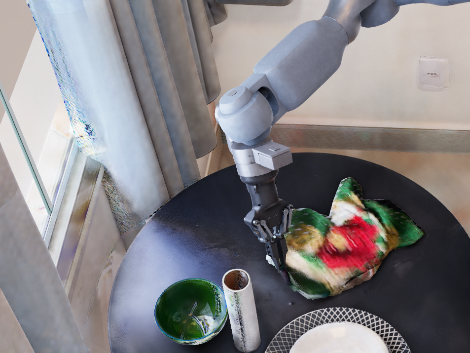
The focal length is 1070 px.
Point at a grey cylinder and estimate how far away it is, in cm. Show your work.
Pixel: (235, 294)
Edge pixels: (228, 313), (255, 307)
Span in pixels = √((255 − 228)² + (313 − 307)²) = 28 px
Physical span ≈ 4.8 cm
Distance = focal length × physical span / span in pixels = 1070 × 4.8 / 28 = 183.4 cm
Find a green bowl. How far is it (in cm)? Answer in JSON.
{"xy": [183, 319], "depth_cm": 199.7}
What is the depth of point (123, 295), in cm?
204.8
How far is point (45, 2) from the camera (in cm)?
178.4
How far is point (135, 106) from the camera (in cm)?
198.0
